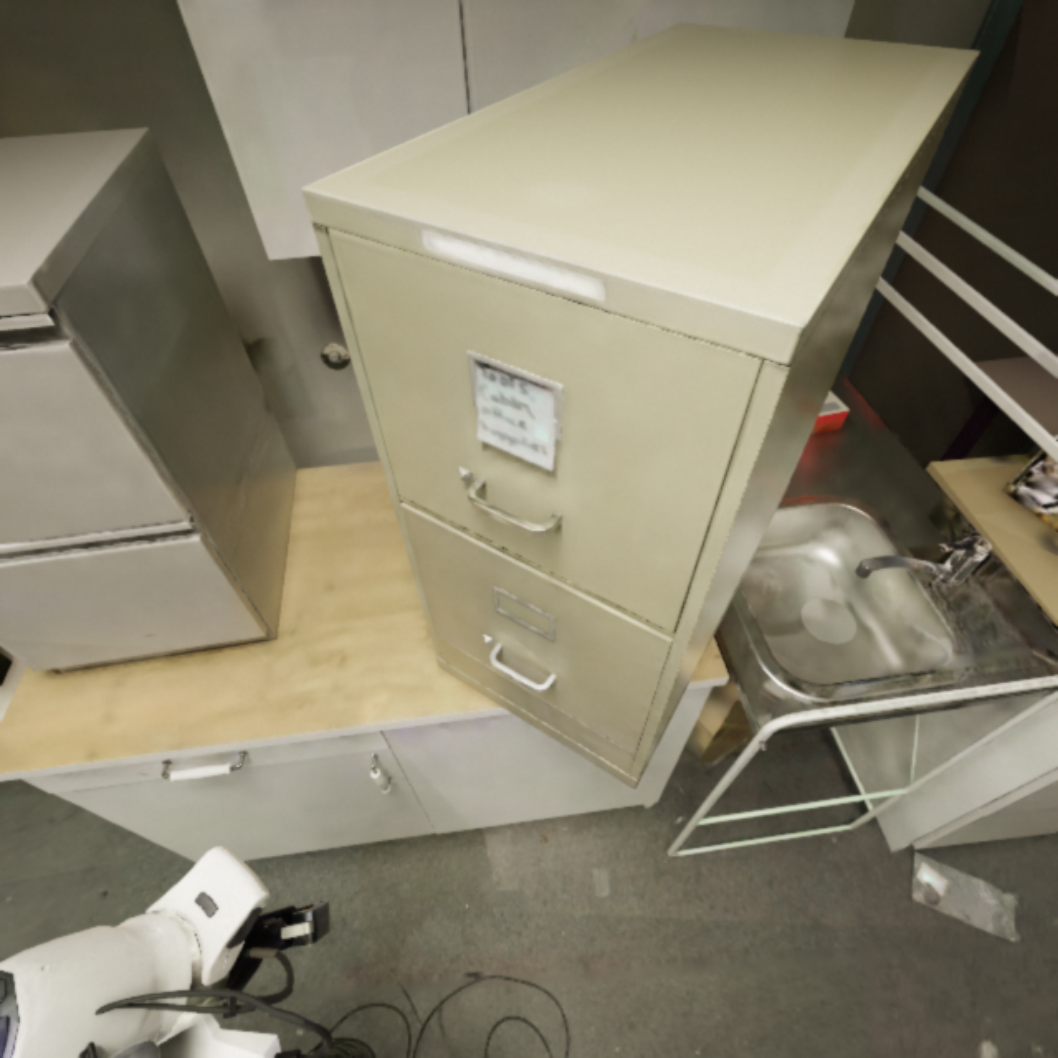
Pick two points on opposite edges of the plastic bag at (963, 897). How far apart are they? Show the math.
True span ~ 12.2 cm
Edge pixels: (955, 917), (973, 877)
Span in the image = sqrt((973 - 955)**2 + (917 - 877)**2) = 44 px
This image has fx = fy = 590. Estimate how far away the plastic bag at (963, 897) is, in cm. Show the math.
Distance = focal length * true span / span in the image = 590 * 12.2 / 44 = 163.6 cm
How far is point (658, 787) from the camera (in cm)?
151.4
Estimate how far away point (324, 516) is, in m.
1.27
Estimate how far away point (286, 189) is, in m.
0.97
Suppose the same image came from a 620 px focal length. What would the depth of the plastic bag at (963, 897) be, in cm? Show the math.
Distance = focal length * true span / span in the image = 620 * 12.2 / 44 = 171.9 cm
